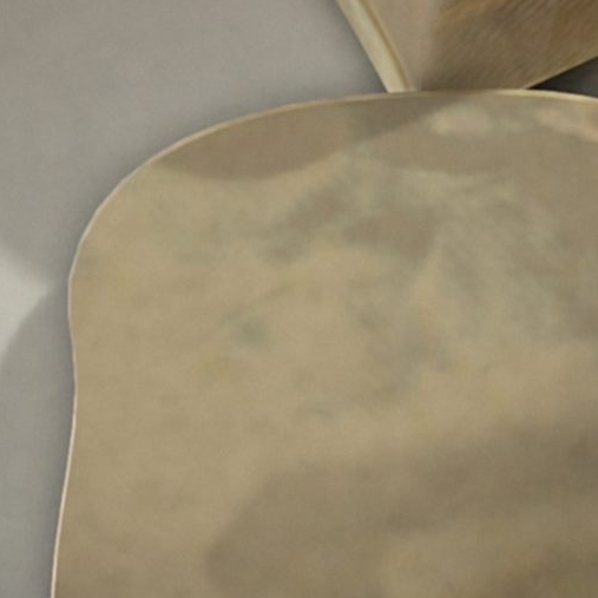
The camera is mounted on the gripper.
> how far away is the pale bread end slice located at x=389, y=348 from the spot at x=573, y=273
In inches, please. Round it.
1 inch
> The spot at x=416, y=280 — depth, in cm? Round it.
13 centimeters
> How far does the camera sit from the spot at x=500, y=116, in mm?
133 millimeters
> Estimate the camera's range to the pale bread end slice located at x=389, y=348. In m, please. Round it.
0.13 meters
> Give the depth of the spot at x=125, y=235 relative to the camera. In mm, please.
137 millimeters
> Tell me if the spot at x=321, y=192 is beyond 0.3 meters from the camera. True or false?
false
